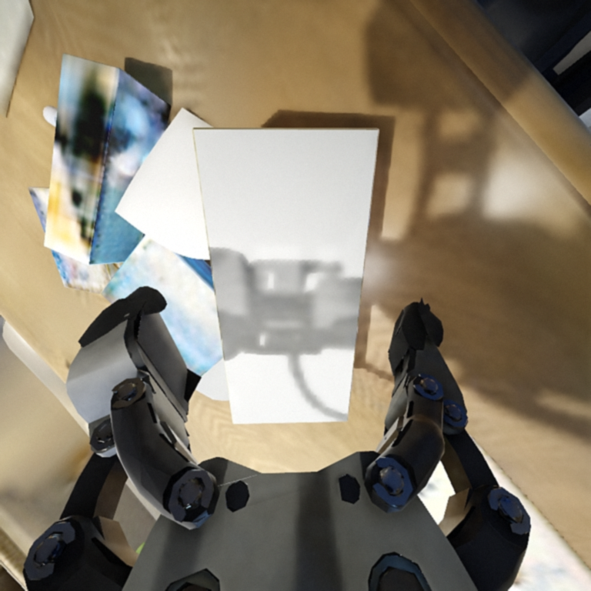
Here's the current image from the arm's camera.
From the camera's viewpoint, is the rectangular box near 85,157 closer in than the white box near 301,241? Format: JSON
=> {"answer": false}
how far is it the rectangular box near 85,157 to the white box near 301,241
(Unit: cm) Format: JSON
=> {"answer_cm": 15.4}
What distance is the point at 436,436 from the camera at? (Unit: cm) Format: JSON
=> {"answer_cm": 6.0}
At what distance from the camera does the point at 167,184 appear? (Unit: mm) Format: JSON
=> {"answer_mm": 168}
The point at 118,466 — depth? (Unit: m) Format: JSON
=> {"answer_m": 0.072}
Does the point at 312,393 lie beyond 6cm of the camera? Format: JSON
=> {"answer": true}
